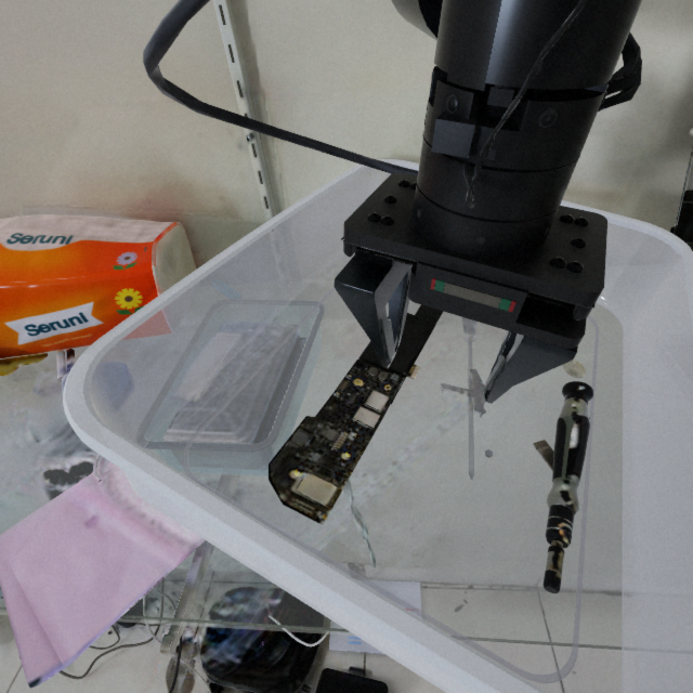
[request] The black screwdriver at <570, 474> and the spot at pixel <520, 57>: which one is nearer to the camera?
[reply] The spot at pixel <520, 57> is closest.
[request] If you measured straight from the spot at pixel <452, 283> to the black screwdriver at <570, 474> with a ruler, what would you get?
[reply] About 154 millimeters.
[request] I'd like the distance from the camera to the spot at pixel <402, 60>.
[reply] The depth is 358 millimeters.
[request] If I'm looking through this camera, how far away is the spot at pixel <188, 46>?
[reply] About 365 millimeters.
[request] Distance of the spot at pixel <564, 497> from the lens?
[reply] Depth: 232 millimeters.
[request] Tell me the distance from the camera to the spot at pixel <400, 253>.
[reply] Estimated at 170 millimeters.
[request] Tell me how far it is between the spot at pixel <400, 253> and the spot at pixel <188, 46>.
[reply] It's about 337 millimeters.
